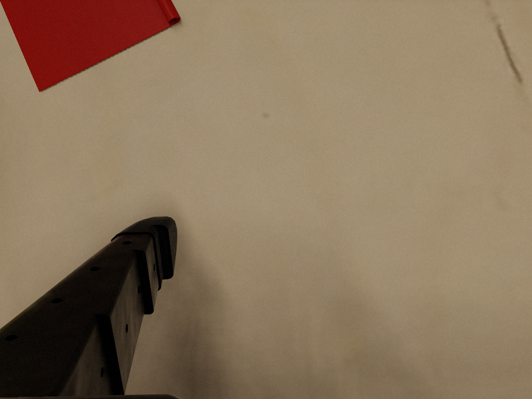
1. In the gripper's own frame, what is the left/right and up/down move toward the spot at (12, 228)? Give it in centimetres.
left by 6.4 centimetres; down by 2.0 centimetres
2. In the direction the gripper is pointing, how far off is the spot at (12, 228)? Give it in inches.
about 1.3 inches
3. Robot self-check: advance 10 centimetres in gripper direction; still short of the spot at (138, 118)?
no
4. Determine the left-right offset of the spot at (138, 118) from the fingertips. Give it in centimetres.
left by 2.9 centimetres
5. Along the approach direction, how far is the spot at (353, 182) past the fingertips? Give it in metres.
about 0.030 metres
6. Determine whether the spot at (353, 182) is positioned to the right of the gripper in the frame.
yes
